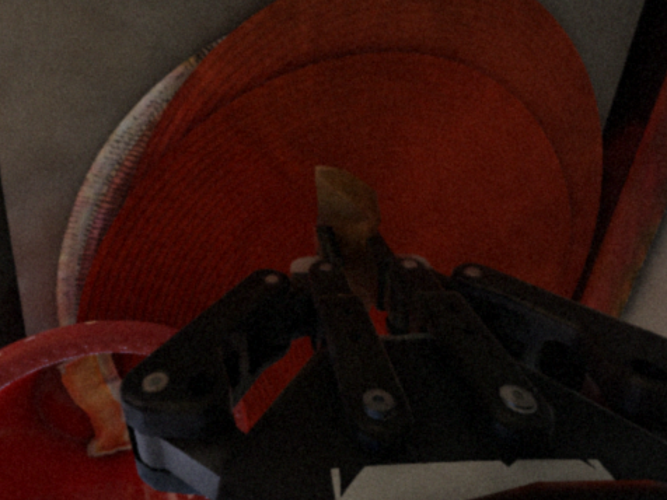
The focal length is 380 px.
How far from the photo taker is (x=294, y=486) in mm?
65

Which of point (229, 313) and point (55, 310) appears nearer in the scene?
point (229, 313)

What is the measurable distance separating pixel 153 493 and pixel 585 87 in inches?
15.41

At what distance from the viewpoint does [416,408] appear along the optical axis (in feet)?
0.266

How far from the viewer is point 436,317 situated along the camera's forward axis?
0.326ft

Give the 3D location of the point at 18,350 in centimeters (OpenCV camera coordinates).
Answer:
(-13.0, 4.1, 14.3)

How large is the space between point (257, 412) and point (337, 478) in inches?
9.27

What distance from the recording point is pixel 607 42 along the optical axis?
0.302 m

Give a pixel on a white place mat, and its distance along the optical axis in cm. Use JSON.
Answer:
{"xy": [177, 79], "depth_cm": 17.3}

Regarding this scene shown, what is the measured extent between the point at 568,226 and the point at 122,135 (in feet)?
1.111

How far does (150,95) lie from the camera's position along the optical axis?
17.0cm

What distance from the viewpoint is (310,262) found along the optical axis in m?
0.139

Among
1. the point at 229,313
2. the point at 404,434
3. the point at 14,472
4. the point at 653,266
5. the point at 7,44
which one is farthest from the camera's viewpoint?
the point at 653,266

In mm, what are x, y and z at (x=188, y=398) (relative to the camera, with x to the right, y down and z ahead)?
(-30, 29, 76)

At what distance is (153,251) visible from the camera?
0.633 ft

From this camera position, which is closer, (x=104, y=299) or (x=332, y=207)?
(x=332, y=207)

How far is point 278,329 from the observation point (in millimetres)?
120

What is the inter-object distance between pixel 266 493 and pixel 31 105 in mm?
192
